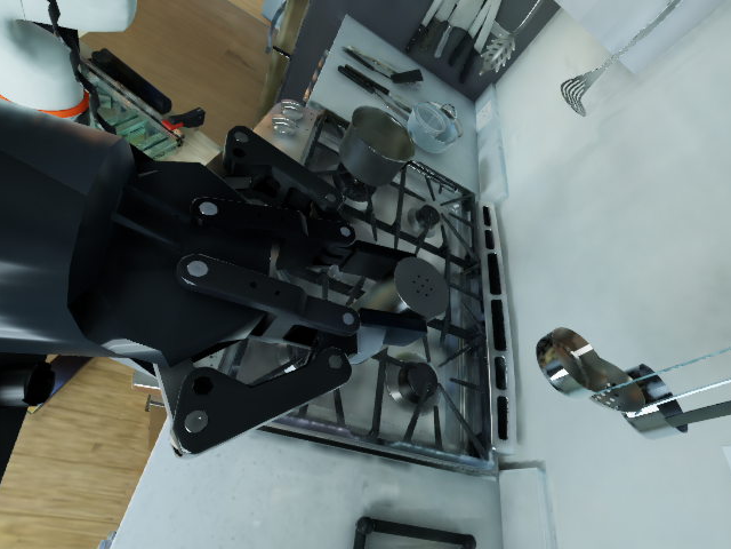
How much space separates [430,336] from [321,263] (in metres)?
0.706

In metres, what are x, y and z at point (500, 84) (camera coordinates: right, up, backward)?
(0.556, 0.777, -1.429)

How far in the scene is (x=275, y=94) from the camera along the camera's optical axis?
1689 millimetres

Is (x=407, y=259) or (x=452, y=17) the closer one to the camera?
(x=407, y=259)

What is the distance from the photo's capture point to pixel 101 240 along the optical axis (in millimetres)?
103

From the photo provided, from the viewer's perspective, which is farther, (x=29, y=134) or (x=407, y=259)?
(x=407, y=259)

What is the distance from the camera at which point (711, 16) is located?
69.2 centimetres

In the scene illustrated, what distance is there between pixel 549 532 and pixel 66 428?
4.439 ft

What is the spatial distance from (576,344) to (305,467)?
1.435 ft

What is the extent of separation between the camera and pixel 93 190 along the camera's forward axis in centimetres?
9.8

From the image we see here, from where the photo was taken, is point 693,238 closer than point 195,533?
No

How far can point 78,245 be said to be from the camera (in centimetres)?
9.6

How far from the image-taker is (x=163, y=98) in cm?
90.5

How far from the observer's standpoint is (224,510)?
494mm

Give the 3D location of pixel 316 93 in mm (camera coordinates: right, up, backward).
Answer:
(-137, 522, -1033)

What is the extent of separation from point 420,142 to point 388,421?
0.839 m

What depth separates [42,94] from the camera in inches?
21.80
